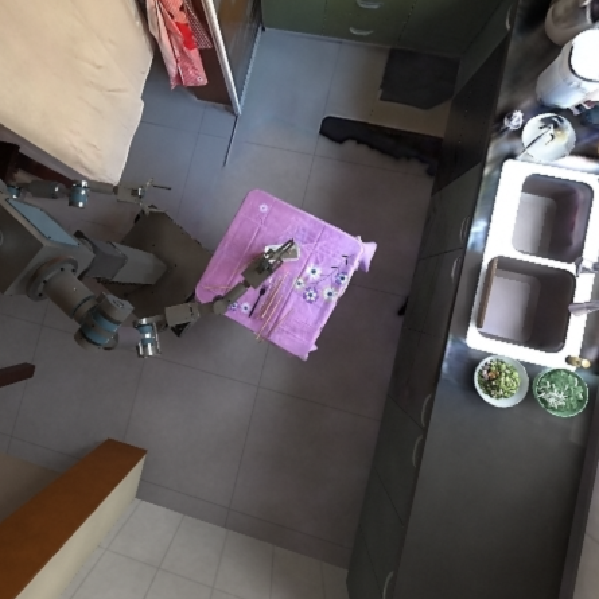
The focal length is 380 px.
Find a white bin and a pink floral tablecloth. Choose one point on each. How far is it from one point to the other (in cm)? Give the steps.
White bin: at (568, 82), depth ≈ 145.1 cm
Pink floral tablecloth: at (338, 249), depth ≈ 176.8 cm
Offset across the image ≈ 102.4 cm
Depth offset = 176.8 − 145.1 = 31.7 cm
Straight-line distance = √(offset across the image² + depth offset²) = √(102.4² + 31.7²) = 107.2 cm
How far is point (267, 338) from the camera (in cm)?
177.6
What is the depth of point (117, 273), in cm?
174.3
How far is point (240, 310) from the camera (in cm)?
180.3
